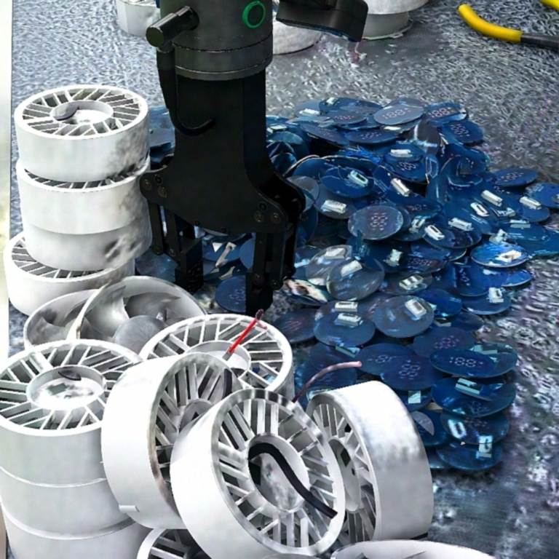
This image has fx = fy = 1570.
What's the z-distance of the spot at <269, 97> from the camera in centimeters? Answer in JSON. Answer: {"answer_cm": 115.1}
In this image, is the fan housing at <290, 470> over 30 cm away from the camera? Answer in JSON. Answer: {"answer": true}
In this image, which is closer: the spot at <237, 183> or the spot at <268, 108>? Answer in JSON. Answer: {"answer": "spot at <237, 183>"}
